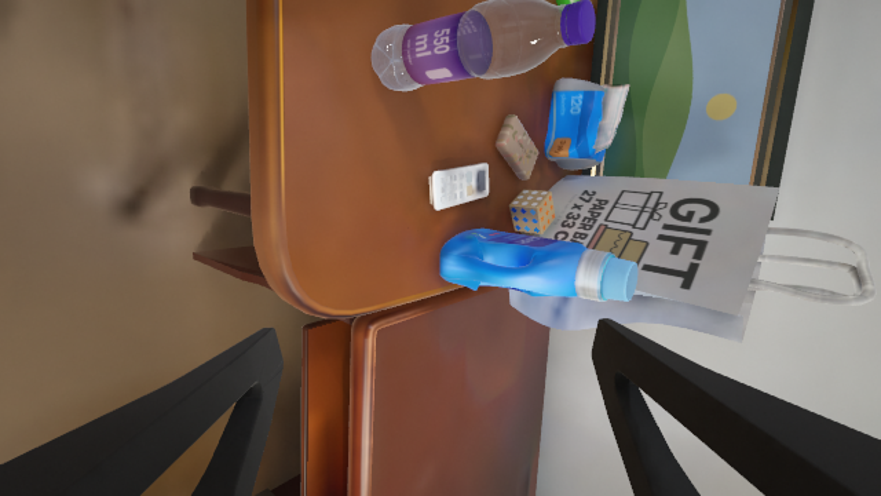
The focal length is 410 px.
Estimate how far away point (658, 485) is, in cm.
9.2
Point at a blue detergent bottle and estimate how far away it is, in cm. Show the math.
Pixel: (471, 258)
Endpoints: (439, 255), (604, 271)
Apparent size = sqrt((604 - 439)^2 + (271 - 255)^2) = 166 px
Real size: about 20.8 cm
Distance = focal length * real size / apparent size = 410 * 20.8 / 166 = 51.4 cm
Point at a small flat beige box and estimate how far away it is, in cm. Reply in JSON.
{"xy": [515, 150], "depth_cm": 65.2}
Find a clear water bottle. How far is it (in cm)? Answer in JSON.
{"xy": [460, 42], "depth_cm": 36.0}
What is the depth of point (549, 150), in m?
0.757
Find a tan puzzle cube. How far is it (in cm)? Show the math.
Pixel: (529, 211)
Endpoints: (511, 212), (554, 212)
Apparent size = 554 - 511 = 43 px
Real size: about 7.5 cm
Distance = focal length * real size / apparent size = 410 * 7.5 / 43 = 71.5 cm
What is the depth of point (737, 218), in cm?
61.6
